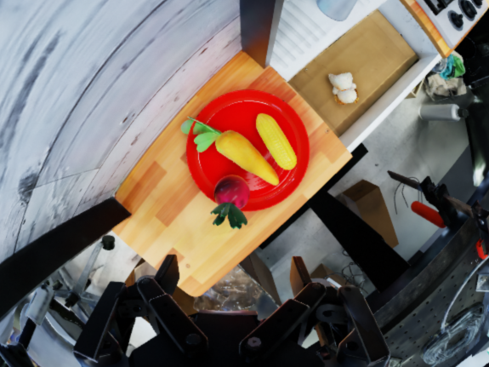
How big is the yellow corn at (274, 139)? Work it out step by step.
Real size ≈ 9.2 cm
Opposite edges: (259, 114), (292, 168)
Apparent size = √((292 − 259)² + (168 − 114)²) = 63 px
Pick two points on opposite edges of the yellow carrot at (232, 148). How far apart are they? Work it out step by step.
Real size ≈ 14.4 cm
Opposite edges: (181, 125), (270, 165)
Apparent size = √((270 − 181)² + (165 − 125)²) = 98 px
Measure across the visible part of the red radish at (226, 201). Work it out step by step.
Real size ≈ 4.5 cm
Opposite edges: (215, 200), (246, 203)
Apparent size = √((246 − 215)² + (203 − 200)²) = 31 px
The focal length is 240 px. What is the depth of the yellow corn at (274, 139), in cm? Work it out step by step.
Distance = focal length × real size / apparent size = 240 × 9.2 / 63 = 35.0 cm
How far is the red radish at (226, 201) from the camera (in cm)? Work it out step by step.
Distance = focal length × real size / apparent size = 240 × 4.5 / 31 = 34.8 cm
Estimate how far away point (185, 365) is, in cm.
7.9
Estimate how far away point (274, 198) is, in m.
0.372
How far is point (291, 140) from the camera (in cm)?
35.1
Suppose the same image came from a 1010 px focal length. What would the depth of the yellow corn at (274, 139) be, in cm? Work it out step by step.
Distance = focal length × real size / apparent size = 1010 × 9.2 / 63 = 147.5 cm
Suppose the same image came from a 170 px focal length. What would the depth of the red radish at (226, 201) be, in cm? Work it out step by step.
Distance = focal length × real size / apparent size = 170 × 4.5 / 31 = 24.7 cm
